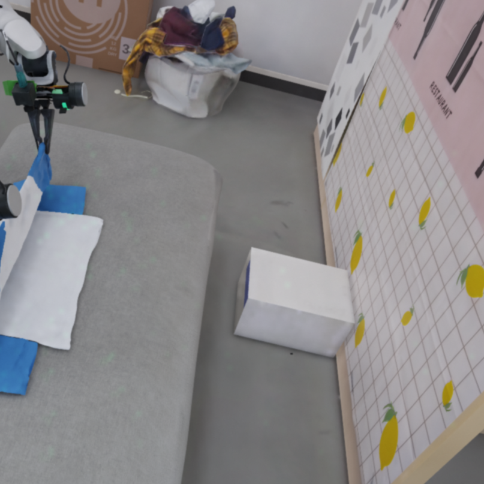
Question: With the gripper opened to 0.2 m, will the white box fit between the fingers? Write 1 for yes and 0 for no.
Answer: 0

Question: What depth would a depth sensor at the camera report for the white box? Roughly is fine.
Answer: 1.4 m

